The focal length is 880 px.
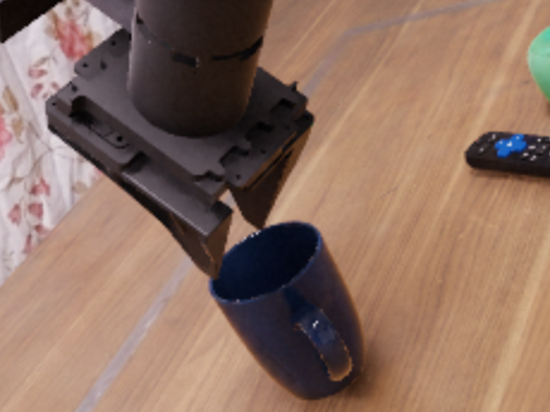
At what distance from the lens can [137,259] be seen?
0.906 m

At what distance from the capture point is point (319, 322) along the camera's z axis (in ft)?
1.738

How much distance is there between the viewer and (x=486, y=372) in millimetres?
557

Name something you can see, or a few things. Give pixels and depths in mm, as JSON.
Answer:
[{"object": "black tv remote", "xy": [486, 154], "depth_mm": 735}, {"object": "mug", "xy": [285, 326], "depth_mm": 560}]

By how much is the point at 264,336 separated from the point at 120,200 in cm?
52.0

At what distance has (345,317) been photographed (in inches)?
22.95

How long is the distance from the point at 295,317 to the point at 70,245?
0.519 metres

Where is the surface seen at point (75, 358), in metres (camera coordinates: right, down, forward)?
(-0.180, 0.138, 0.803)

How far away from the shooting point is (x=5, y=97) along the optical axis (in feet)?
3.416

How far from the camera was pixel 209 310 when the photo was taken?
76.8 centimetres

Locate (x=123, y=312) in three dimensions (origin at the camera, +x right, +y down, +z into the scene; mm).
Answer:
(-142, 101, 831)

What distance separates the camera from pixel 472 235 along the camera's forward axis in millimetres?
685

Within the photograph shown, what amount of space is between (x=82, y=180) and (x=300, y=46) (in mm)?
341

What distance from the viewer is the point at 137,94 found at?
40.8 centimetres

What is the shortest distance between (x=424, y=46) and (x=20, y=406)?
58.9 cm
